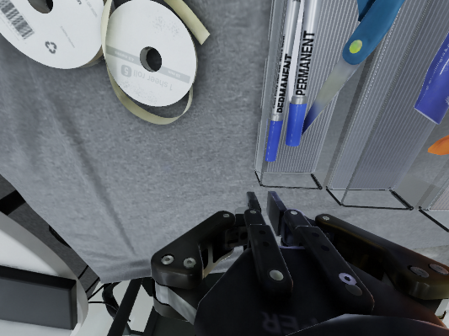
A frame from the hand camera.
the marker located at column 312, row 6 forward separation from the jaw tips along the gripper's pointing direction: 19 mm
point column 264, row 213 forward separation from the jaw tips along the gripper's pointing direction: 103 mm
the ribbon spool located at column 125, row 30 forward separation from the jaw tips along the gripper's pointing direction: 22 mm
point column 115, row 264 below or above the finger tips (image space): below
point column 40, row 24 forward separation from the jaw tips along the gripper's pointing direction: 18 mm
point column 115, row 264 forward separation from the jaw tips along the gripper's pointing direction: 136 mm
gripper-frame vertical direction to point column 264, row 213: down
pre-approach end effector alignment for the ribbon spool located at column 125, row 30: left 119 mm; up 147 mm
